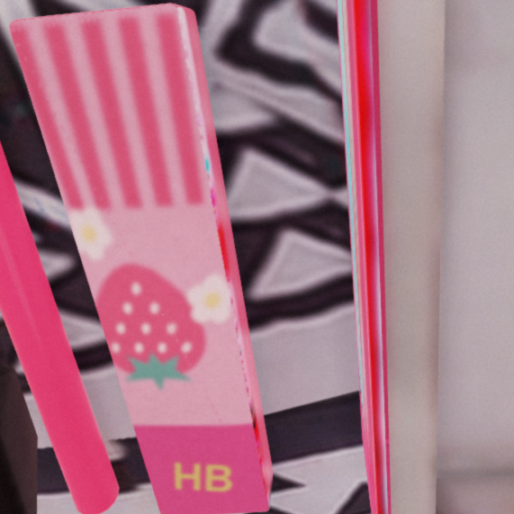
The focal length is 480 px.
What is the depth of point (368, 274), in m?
0.09
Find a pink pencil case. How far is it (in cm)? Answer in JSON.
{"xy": [173, 299], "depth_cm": 14.5}
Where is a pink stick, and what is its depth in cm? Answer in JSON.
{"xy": [67, 419], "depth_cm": 16.7}
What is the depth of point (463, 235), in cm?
11.3
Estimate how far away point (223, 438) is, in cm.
16.7
